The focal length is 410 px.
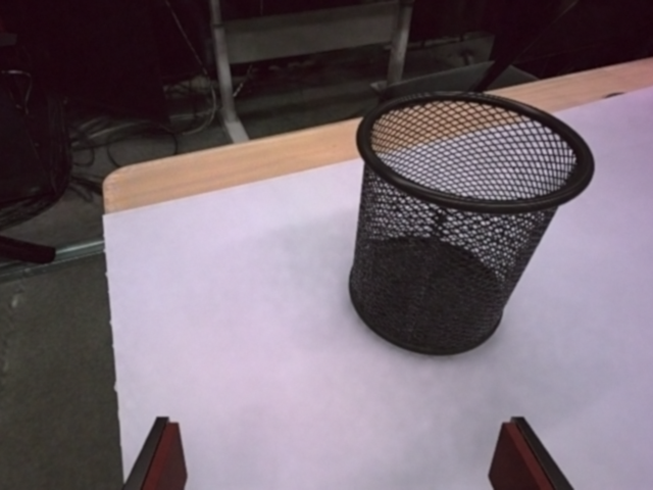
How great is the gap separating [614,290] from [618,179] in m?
0.12

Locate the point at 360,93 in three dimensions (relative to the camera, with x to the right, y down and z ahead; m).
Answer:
(0.153, -0.701, 1.911)

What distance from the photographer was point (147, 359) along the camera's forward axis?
20.0cm

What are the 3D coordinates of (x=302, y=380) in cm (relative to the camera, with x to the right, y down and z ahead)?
(-1.2, 6.5, 19.7)

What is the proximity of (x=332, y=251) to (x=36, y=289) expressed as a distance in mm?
1082

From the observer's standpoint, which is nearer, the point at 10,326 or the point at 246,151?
the point at 246,151

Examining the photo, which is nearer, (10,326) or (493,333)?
(493,333)

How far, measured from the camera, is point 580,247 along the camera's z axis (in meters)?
0.27

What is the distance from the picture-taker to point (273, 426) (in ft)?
0.59

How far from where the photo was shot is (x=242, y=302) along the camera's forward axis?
22.9 centimetres

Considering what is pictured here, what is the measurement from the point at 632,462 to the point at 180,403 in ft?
0.64

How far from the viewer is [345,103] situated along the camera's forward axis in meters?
1.83

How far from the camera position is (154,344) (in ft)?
0.68

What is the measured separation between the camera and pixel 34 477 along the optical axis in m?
0.72

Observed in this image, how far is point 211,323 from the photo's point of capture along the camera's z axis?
8.59 inches

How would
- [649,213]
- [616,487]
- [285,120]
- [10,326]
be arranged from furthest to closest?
[285,120], [10,326], [649,213], [616,487]

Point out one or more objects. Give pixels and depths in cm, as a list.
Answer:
- black mesh cup (418, 291): 18.1 cm

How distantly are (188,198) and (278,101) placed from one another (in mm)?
1662
